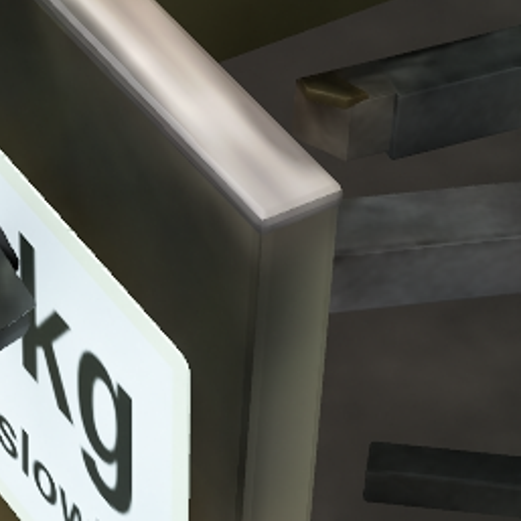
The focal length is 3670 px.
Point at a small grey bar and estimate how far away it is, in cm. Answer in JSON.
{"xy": [406, 469], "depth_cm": 84.9}
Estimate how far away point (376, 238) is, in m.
0.893
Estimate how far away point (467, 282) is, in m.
0.902
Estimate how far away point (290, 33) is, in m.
0.990
